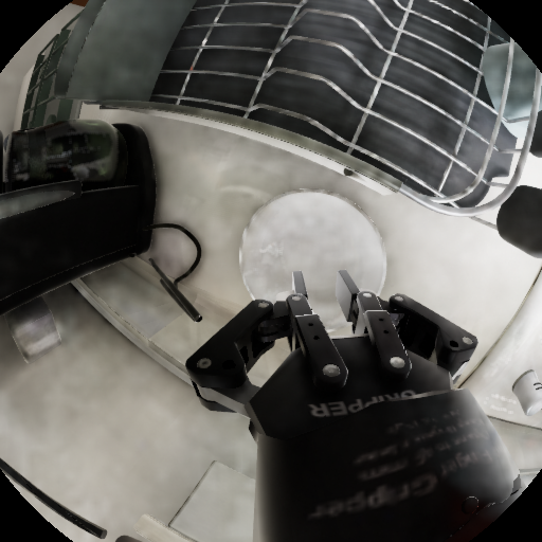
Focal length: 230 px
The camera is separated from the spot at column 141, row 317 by 25.8 centimetres.
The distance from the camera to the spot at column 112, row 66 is 11.3 centimetres.
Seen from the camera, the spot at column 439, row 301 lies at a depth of 19.7 centimetres.
